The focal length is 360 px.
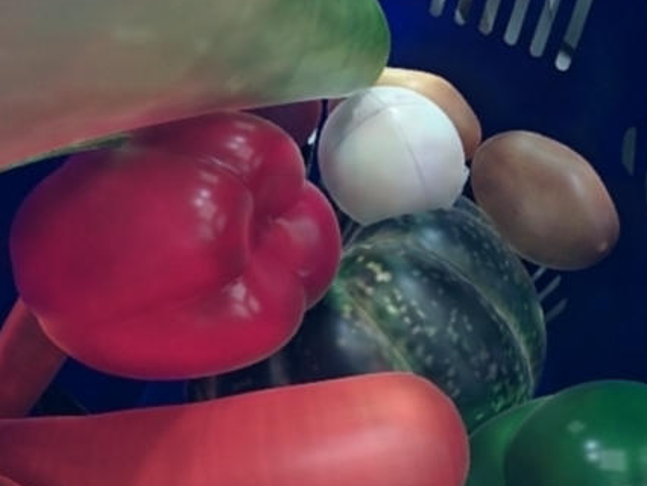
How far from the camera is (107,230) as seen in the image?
6.1 centimetres

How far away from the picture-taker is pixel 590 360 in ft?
0.389

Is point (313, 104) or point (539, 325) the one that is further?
point (313, 104)

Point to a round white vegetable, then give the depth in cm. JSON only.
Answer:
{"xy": [369, 149], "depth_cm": 11.9}

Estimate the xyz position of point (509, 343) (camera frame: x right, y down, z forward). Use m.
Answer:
(0.059, 0.033, 0.102)

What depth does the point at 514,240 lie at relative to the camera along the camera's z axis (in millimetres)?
147

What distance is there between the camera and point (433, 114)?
12.2 centimetres

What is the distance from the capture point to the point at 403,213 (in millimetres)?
124

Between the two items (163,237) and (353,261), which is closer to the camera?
(163,237)

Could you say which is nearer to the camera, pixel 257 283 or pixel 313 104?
pixel 257 283

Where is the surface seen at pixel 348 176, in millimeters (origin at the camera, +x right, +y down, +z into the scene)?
(9, -23, 126)

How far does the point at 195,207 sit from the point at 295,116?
0.397 feet

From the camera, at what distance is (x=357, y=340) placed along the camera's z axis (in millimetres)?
95

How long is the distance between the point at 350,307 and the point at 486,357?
4.4cm

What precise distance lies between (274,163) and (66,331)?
0.065 metres

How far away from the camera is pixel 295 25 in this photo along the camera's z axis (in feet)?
0.231

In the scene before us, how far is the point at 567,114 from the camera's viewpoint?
0.157 meters

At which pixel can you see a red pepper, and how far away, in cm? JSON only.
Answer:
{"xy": [208, 293], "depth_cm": 6.8}

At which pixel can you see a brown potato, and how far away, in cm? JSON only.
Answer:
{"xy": [549, 230], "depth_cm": 12.6}
